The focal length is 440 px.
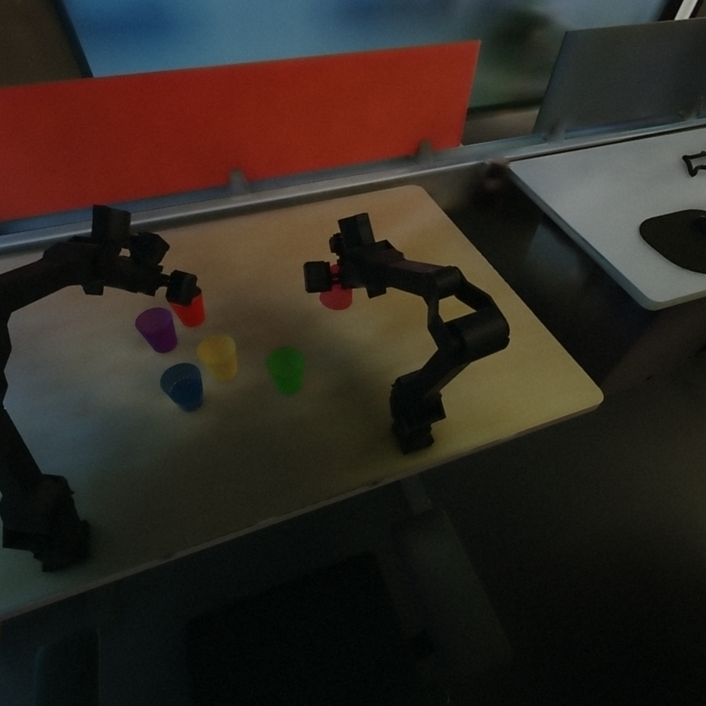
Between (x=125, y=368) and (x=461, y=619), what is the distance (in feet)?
2.71

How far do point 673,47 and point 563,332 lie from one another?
102.4 cm

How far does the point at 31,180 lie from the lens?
1116mm

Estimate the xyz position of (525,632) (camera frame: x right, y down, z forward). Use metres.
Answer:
(0.507, 0.822, 1.299)

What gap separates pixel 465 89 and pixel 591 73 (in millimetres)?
473

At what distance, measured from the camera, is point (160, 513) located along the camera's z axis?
30.42 inches

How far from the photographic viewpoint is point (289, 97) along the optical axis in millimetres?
1179

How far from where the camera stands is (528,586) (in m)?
1.38

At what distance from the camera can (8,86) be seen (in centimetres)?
96.8

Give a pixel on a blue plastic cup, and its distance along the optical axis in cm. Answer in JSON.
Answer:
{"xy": [179, 384], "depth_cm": 89.3}

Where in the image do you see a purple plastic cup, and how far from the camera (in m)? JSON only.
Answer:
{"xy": [163, 336], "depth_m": 0.945}

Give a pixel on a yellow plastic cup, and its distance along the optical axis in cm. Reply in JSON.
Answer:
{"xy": [210, 354], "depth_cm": 94.4}

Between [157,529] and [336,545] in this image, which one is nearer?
[157,529]

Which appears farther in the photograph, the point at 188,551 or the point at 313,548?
the point at 313,548

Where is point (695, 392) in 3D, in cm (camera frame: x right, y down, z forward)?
(144.3, 16.5, 185.4)

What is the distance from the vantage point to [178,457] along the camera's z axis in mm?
839

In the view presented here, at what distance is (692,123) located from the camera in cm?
173.9

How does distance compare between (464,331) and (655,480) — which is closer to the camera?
(464,331)

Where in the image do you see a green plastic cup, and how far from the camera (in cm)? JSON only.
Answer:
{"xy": [292, 361], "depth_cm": 93.5}

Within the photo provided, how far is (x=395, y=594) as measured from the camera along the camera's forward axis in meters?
1.35

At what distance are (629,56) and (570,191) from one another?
497mm
